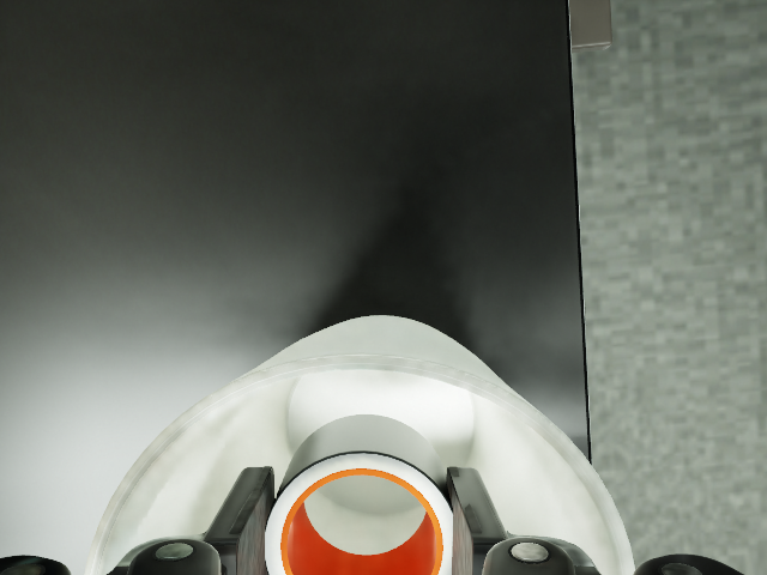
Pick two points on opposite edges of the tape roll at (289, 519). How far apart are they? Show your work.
Actual size ~ 3.1 cm
Edge pixels: (277, 494), (449, 494)
Size in the image = 449 - 277 = 172 px
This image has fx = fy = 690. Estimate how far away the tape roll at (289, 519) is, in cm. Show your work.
Distance = focal length * actual size / size in the image = 690 * 3.1 / 172 = 12.4 cm
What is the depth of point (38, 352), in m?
0.22
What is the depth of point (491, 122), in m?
0.20
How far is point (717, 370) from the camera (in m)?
0.95
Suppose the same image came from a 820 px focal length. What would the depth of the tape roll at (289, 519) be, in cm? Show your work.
Distance = focal length * actual size / size in the image = 820 * 3.1 / 172 = 14.8 cm
